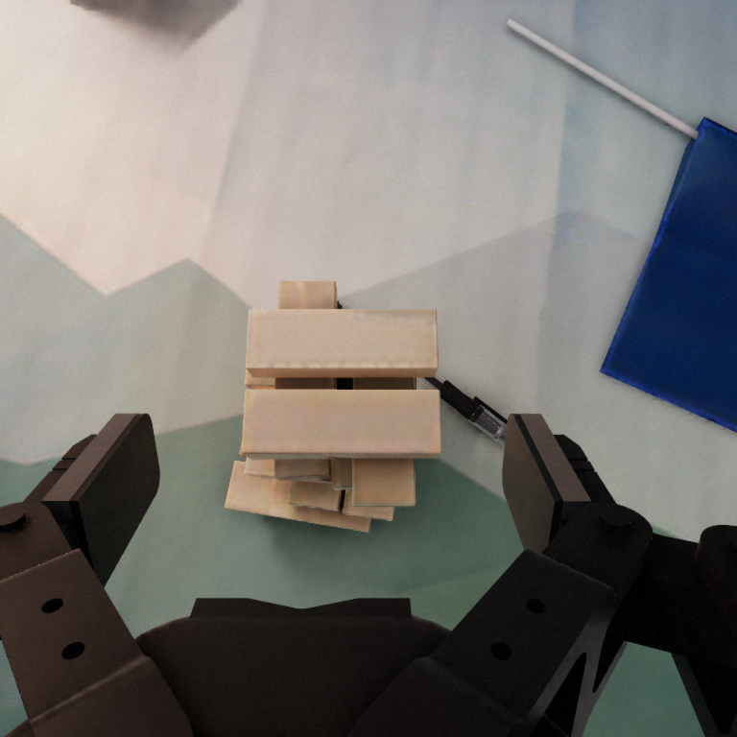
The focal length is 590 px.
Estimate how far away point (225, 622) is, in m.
0.080
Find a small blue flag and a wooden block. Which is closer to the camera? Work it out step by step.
Small blue flag: at (670, 348), depth ≈ 35.3 cm
Wooden block: at (314, 333), depth ≈ 23.2 cm
Comparison: 23.2 < 35.3
Closer to the camera: wooden block
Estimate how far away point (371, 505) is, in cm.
22.9
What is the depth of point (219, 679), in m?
0.072
